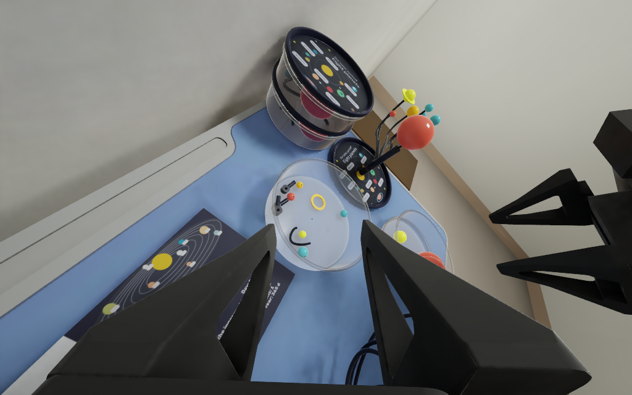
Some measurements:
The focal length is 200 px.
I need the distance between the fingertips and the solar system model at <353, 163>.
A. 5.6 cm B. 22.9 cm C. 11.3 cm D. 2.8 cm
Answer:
B
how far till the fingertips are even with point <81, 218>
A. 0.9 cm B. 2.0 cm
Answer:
B
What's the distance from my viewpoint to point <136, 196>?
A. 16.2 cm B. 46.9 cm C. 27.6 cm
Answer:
A
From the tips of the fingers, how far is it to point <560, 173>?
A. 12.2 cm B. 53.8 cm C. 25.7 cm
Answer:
C
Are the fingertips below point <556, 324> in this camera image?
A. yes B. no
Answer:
B
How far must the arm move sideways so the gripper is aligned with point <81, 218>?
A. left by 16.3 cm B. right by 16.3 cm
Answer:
A
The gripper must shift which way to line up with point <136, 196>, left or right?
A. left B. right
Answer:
A
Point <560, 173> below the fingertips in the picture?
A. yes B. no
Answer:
B
